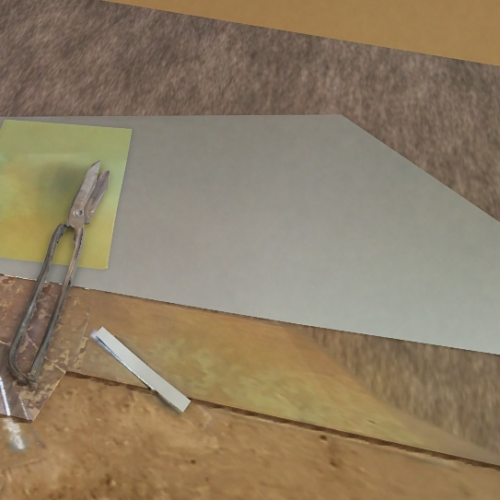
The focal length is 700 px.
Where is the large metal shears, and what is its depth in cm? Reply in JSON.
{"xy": [93, 194], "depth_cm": 133.3}
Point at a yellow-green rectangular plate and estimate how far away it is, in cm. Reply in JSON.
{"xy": [41, 190], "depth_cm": 134.6}
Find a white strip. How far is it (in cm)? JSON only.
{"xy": [119, 350], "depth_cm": 111.4}
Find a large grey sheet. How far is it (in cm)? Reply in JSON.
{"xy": [218, 200], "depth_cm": 135.7}
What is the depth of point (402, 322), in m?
1.185
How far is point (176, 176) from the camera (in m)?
1.396
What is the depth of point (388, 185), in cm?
141.5
